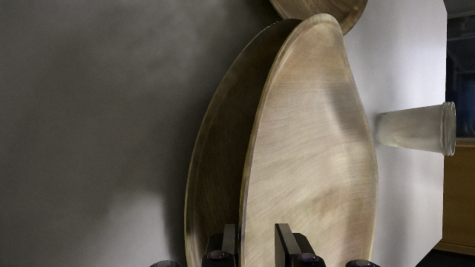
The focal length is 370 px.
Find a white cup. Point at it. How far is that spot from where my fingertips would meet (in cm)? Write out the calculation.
Where the fingertips would meet: at (256, 244), depth: about 18.0 cm
White cup: at (433, 136), depth: about 48.5 cm
Forward = object depth - fingertip depth = 48.5 - 18.0 = 30.5 cm
Right of the fingertips: about 24.7 cm
Down from the fingertips: about -5.0 cm
Distance = sqrt(forward^2 + right^2 + down^2) = sqrt(30.5^2 + 24.7^2 + (-5.0)^2) = 39.6 cm
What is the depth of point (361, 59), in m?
0.48
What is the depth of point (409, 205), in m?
0.75
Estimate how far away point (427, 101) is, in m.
0.93
